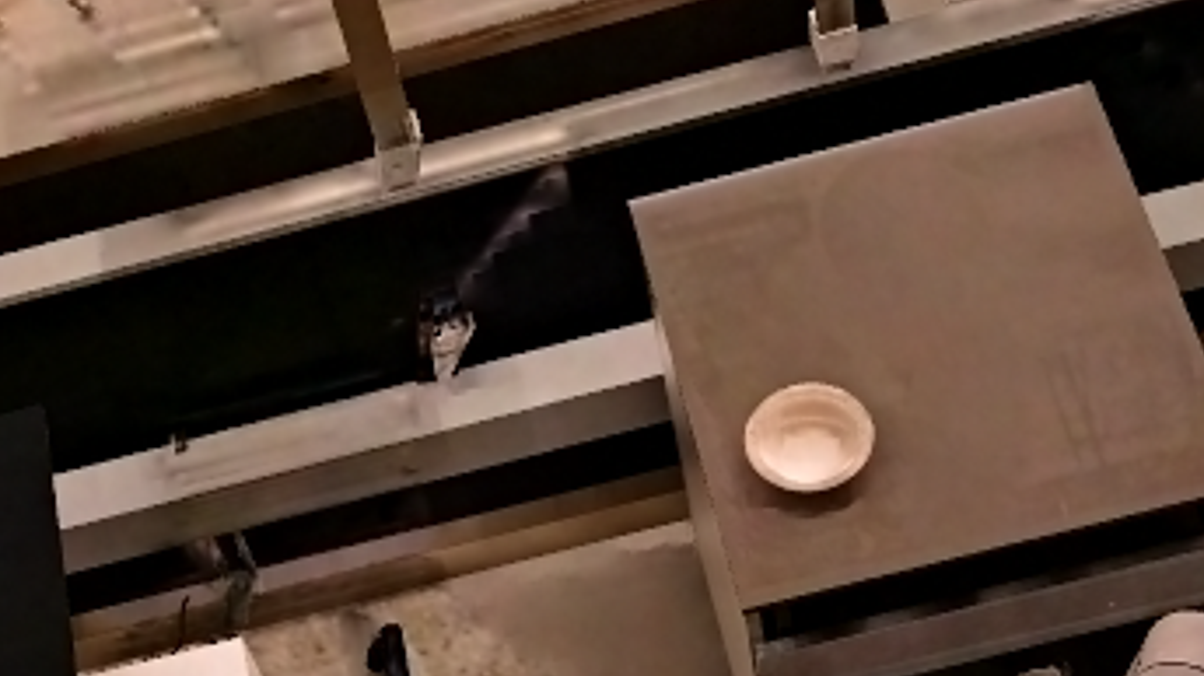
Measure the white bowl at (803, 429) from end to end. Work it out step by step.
Actual size ≈ 14.9 cm
Edges: (746, 437), (874, 437)
Apparent size = 874 - 746 = 128 px
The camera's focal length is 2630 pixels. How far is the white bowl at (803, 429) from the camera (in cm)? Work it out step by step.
Distance from the camera = focal length × actual size / apparent size = 2630 × 14.9 / 128 = 306.1 cm
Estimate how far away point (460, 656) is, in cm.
409.8
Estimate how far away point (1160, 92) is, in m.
3.653
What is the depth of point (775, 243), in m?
3.300
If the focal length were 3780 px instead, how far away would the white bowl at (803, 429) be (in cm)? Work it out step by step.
Distance from the camera = focal length × actual size / apparent size = 3780 × 14.9 / 128 = 440.0 cm
